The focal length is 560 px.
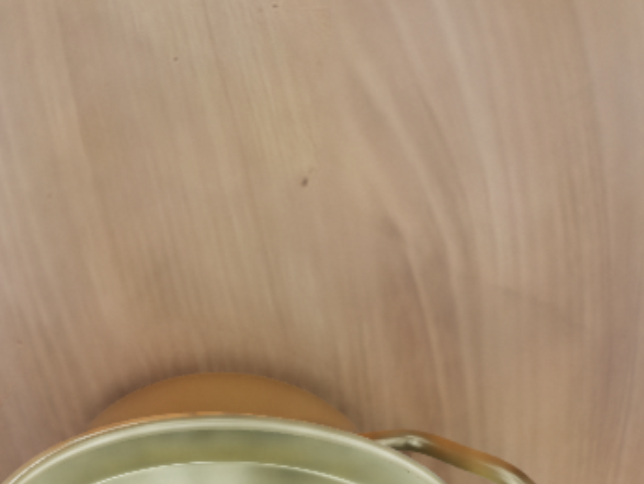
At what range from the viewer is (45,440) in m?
0.194

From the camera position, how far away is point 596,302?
213 millimetres

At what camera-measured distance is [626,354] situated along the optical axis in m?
0.221

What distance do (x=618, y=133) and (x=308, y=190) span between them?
127mm

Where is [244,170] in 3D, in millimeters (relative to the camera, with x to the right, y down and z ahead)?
(-25, -24, 183)

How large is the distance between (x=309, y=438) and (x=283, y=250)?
0.257 feet

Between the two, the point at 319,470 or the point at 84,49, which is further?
the point at 84,49

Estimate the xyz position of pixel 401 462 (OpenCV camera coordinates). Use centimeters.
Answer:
(2.1, 5.5, 13.2)

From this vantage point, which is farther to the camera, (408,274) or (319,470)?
(408,274)

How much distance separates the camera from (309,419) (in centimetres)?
16.6

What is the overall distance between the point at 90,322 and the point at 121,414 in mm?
40

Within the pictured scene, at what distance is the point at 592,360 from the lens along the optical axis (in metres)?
0.219

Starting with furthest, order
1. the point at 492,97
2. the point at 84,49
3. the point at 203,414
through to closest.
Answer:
1. the point at 492,97
2. the point at 84,49
3. the point at 203,414

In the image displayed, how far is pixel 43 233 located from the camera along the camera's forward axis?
7.00 inches

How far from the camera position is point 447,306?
8.01 inches

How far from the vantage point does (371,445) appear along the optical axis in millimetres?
130

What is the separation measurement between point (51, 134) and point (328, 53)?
0.321ft
